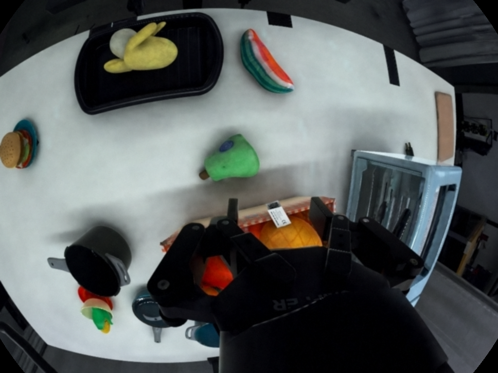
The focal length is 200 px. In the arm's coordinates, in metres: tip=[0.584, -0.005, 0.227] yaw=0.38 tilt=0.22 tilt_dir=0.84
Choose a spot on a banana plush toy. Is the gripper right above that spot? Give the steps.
Banana plush toy: at (161, 56)
Where the gripper would land: (242, 175)
Gap right in the image ~ -0.113 m
Gap up in the image ~ 0.171 m
Image right, in the arm's axes = (cos(yaw), sin(yaw)) = (cos(0.38), sin(0.38)) = (0.929, 0.371)
Image up, in the arm's axes = (-sin(yaw), cos(yaw)) = (-0.371, 0.929)
Move = gap right * image right + gap up * image up = -0.113 * (0.929, 0.371) + 0.171 * (-0.371, 0.929) = (-0.168, 0.117) m
Goal = tip + move = (0.584, -0.005) + (-0.168, 0.117) = (0.416, 0.112) m
Length of the move = sqrt((-0.168)**2 + 0.117**2) = 0.205 m
Lined up (within 0.02 m)? 0.205 >= 0.02, so no
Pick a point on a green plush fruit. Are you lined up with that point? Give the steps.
Green plush fruit: at (230, 155)
Where the gripper would land: (242, 175)
Gap right in the image ~ -0.020 m
Gap up in the image ~ 0.032 m
Image right, in the arm's axes = (cos(yaw), sin(yaw)) = (cos(0.38), sin(0.38)) = (0.929, 0.371)
Image up, in the arm's axes = (-sin(yaw), cos(yaw)) = (-0.371, 0.929)
Move = gap right * image right + gap up * image up = -0.020 * (0.929, 0.371) + 0.032 * (-0.371, 0.929) = (-0.030, 0.022) m
Goal = tip + move = (0.584, -0.005) + (-0.030, 0.022) = (0.554, 0.017) m
Length of the move = sqrt((-0.030)**2 + 0.022**2) = 0.037 m
Lined up (within 0.02 m)? 0.037 >= 0.02, so no
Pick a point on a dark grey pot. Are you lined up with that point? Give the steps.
Dark grey pot: at (108, 267)
Where the gripper would land: (242, 175)
Gap right in the image ~ -0.281 m
Gap up in the image ~ -0.183 m
Image right, in the arm's axes = (cos(yaw), sin(yaw)) = (cos(0.38), sin(0.38)) = (0.929, 0.371)
Image up, in the arm's axes = (-sin(yaw), cos(yaw)) = (-0.371, 0.929)
Move = gap right * image right + gap up * image up = -0.281 * (0.929, 0.371) + (-0.183) * (-0.371, 0.929) = (-0.193, -0.274) m
Goal = tip + move = (0.584, -0.005) + (-0.193, -0.274) = (0.391, -0.279) m
Length of the move = sqrt((-0.193)**2 + (-0.274)**2) = 0.335 m
Lined up (within 0.02 m)? 0.335 >= 0.02, so no
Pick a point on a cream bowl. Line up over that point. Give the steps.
Cream bowl: at (96, 303)
Where the gripper would land: (242, 175)
Gap right in the image ~ -0.335 m
Gap up in the image ~ -0.264 m
Image right, in the arm's axes = (cos(yaw), sin(yaw)) = (cos(0.38), sin(0.38)) = (0.929, 0.371)
Image up, in the arm's axes = (-sin(yaw), cos(yaw)) = (-0.371, 0.929)
Move = gap right * image right + gap up * image up = -0.335 * (0.929, 0.371) + (-0.264) * (-0.371, 0.929) = (-0.213, -0.370) m
Goal = tip + move = (0.584, -0.005) + (-0.213, -0.370) = (0.371, -0.375) m
Length of the move = sqrt((-0.213)**2 + (-0.370)**2) = 0.427 m
Lined up already (within 0.02 m)? 0.427 >= 0.02, so no
